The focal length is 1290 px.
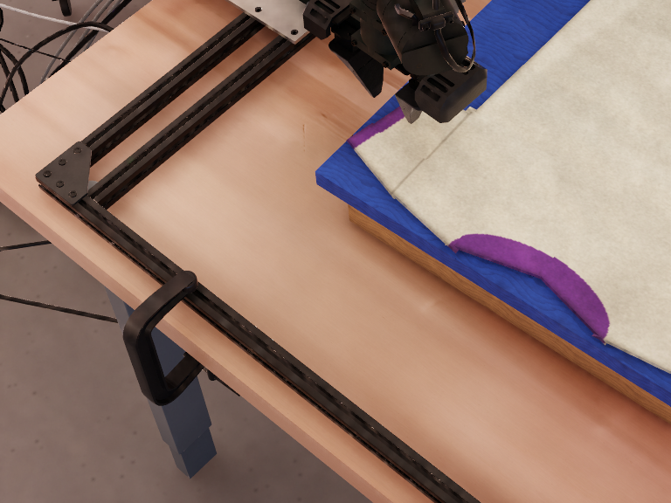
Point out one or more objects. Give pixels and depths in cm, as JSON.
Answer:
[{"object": "board", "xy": [634, 374], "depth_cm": 107.4}]

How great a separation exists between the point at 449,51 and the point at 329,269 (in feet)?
0.974

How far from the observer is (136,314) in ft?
3.877

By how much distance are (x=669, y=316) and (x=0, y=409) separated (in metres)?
1.366

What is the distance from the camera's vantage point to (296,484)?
80.29 inches

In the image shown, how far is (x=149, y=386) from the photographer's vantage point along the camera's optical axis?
4.089 feet

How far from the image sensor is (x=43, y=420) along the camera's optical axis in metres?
2.132

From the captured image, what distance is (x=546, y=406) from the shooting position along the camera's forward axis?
114.9cm

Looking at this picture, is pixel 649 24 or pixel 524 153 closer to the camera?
pixel 524 153

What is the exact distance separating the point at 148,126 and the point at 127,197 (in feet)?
0.314

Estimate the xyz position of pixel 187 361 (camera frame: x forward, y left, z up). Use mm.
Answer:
(1306, 150, -111)

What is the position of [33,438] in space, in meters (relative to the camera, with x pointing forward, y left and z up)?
(2.113, 0.495, -0.307)

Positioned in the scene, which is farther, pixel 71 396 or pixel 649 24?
pixel 71 396

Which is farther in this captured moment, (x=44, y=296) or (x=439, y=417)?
(x=44, y=296)

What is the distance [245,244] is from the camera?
1.271 meters

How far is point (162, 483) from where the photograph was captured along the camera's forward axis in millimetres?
2054

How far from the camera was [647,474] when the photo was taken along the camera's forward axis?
1106 millimetres

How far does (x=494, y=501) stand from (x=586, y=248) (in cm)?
23.5
